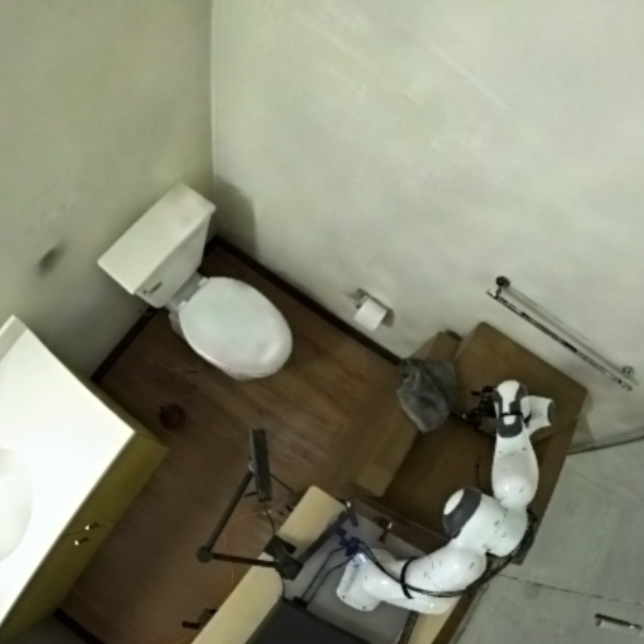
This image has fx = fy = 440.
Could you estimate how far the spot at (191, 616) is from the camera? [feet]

Approx. 5.9 feet.

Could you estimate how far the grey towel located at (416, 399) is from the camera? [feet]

Approx. 5.2 feet.

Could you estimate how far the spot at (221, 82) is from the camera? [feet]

Approx. 4.6 feet.

